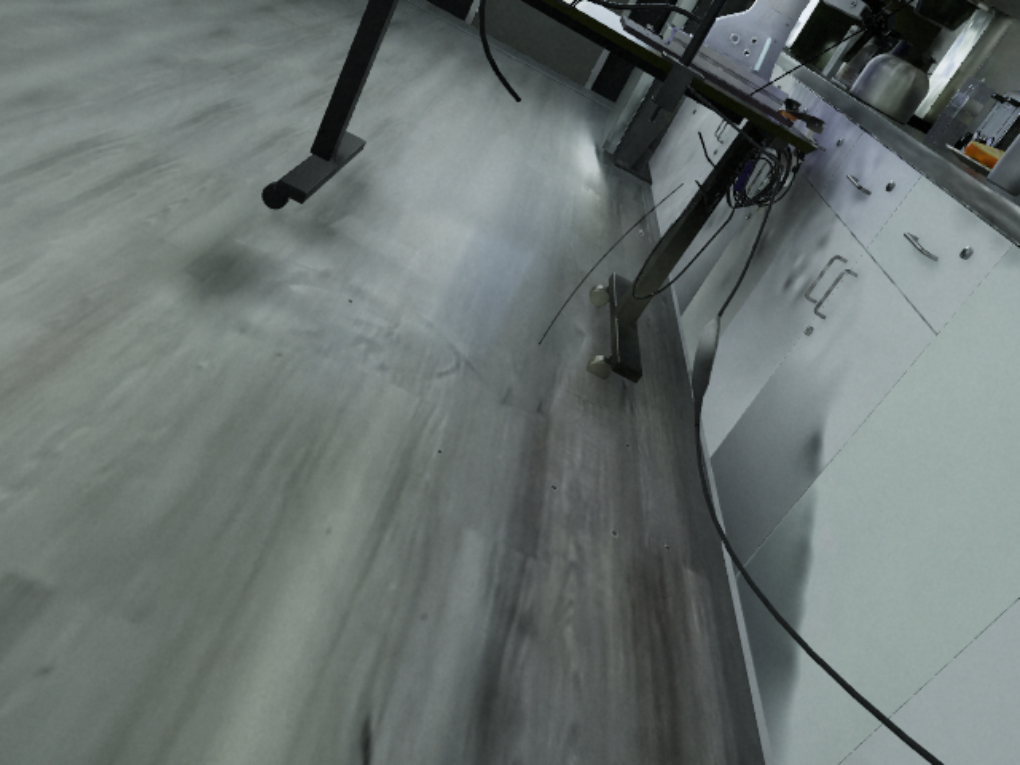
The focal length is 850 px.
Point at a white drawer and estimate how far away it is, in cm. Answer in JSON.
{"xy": [872, 188], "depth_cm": 175.4}
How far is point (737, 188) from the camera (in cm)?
207.3
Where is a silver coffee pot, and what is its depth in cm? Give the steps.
Pixel: (883, 91)
Edge pixels: (867, 62), (925, 95)
Size in the image = sqrt((925 - 867)^2 + (95 - 62)^2) = 67 px
True size: about 16.4 cm
Distance from the camera = focal length * true size / size in the image = 850 * 16.4 / 67 = 208.1 cm
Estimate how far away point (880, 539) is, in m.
1.21
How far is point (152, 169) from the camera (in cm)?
201.9
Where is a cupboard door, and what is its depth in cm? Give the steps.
Pixel: (842, 341)
Edge pixels: (720, 505), (900, 290)
Size in the image = sqrt((900 - 720)^2 + (505 - 290)^2) = 280 px
True size: about 54.7 cm
Distance from the camera = focal length * true size / size in the image = 850 * 54.7 / 280 = 166.1 cm
